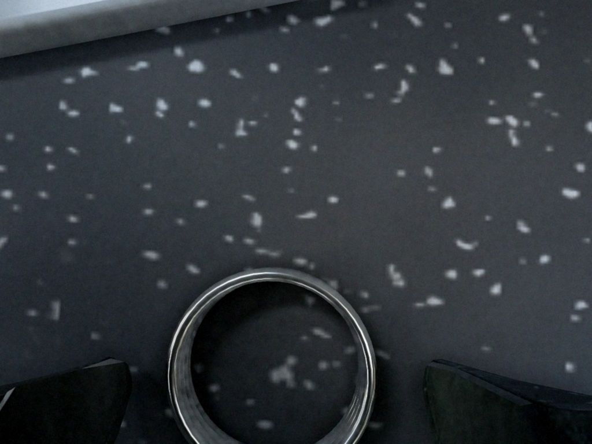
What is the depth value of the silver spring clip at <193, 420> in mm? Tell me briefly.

132 millimetres or so.

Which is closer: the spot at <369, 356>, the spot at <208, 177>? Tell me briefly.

The spot at <369, 356> is closer.

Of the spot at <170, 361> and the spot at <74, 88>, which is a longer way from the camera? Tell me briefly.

The spot at <74, 88> is farther.

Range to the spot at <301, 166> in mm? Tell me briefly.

Maybe 149 millimetres.

